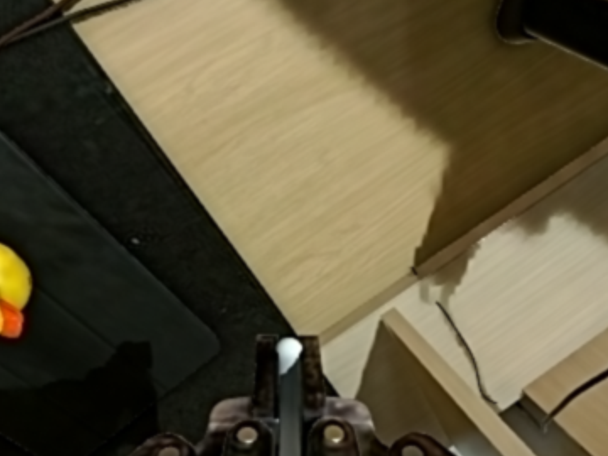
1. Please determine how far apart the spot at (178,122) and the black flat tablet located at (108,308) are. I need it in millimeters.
153 millimetres
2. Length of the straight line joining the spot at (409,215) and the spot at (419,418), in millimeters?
246 millimetres
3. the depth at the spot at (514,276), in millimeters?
510 millimetres
